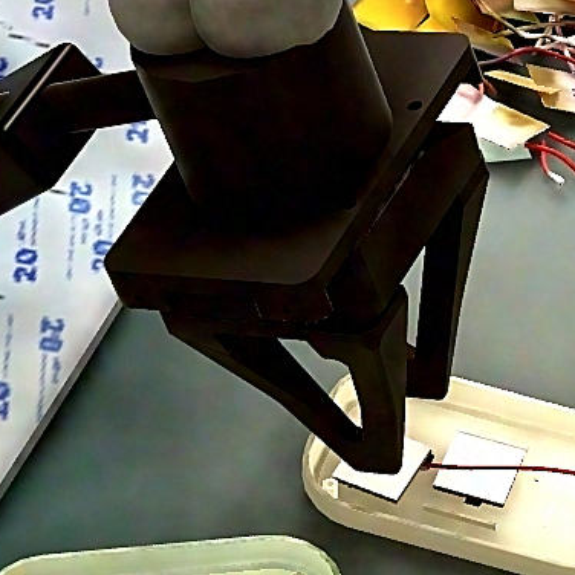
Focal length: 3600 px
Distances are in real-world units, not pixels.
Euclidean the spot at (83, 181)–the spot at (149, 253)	15.6 cm
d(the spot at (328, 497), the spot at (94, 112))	12.5 cm
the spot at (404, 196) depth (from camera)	93.2 cm
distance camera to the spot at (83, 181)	107.7 cm
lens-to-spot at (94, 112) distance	95.6 cm
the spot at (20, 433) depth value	100.8 cm
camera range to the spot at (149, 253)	92.5 cm
